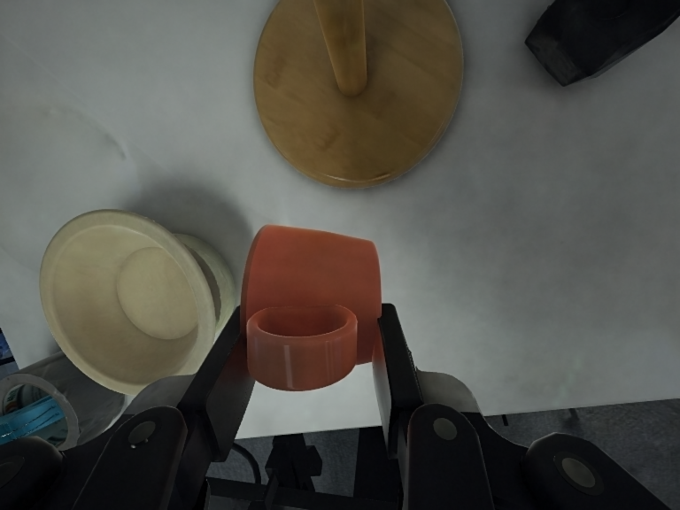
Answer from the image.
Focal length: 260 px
Range to the coral-red mug, in m? Leave out the unit.
=> 0.076
What's the grasp width for the coral-red mug, in m? Leave out the unit.
=> 0.040
Tell me the distance from the viewpoint to the wooden mug tree stand @ x=362, y=95. (in m) Leave out the unit.
=> 0.202
